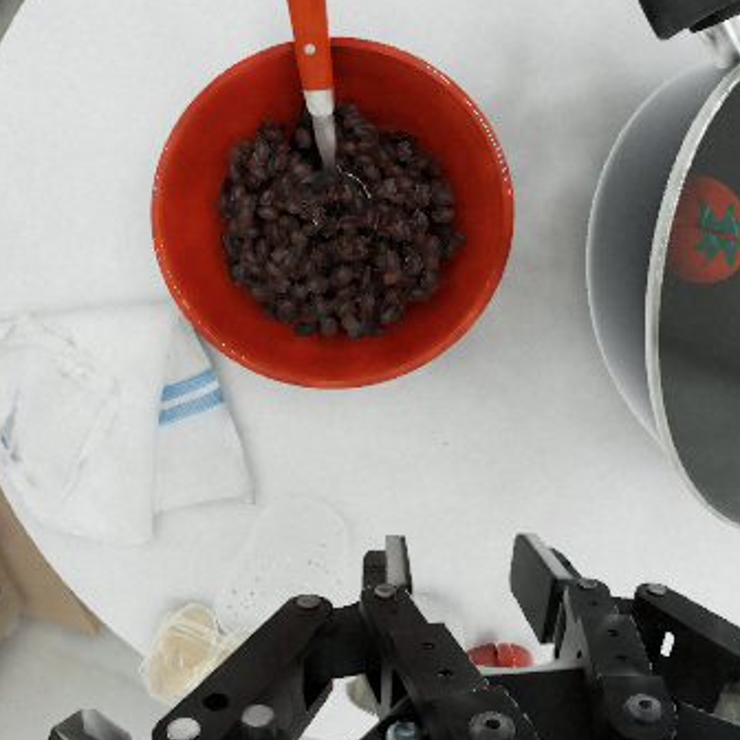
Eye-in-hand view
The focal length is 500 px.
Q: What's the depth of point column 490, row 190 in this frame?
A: 21.1 cm.
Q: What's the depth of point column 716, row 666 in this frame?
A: 7.8 cm.
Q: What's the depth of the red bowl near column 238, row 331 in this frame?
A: 24.3 cm.
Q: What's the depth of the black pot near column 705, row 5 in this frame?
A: 12.2 cm.
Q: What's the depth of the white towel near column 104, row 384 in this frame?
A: 30.0 cm.
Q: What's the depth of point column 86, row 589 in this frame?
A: 38.7 cm.
